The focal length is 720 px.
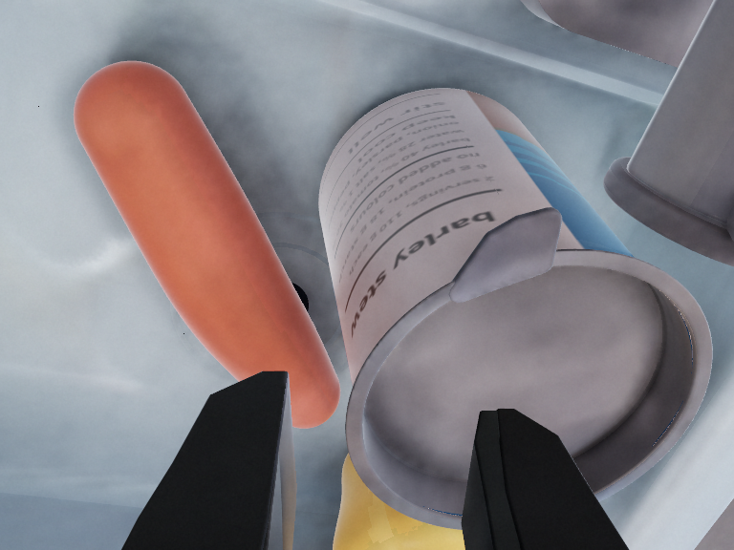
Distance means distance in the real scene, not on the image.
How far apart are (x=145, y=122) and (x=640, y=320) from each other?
10.5 cm

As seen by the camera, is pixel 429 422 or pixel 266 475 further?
pixel 429 422

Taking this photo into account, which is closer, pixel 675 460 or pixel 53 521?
pixel 675 460

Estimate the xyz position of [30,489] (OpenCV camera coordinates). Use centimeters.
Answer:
(-10.5, 6.7, 22.3)

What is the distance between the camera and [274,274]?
0.579 ft

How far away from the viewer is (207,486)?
92 millimetres

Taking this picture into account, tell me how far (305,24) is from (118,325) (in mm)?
99

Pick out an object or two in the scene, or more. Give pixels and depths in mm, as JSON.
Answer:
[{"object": "orange-red carrot", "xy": [197, 198], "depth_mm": 157}]

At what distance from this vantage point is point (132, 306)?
200 mm

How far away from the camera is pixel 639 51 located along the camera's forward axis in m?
0.114

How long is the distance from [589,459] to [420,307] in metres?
0.062

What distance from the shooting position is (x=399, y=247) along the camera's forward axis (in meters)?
0.129

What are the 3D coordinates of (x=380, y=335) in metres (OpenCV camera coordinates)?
(0.002, 0.010, 0.119)

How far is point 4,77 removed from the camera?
0.164m

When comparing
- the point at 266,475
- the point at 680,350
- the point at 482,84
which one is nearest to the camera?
the point at 266,475

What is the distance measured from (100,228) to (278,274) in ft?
0.163

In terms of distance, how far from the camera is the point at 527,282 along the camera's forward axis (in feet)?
0.403

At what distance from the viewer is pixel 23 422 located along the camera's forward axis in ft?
0.706
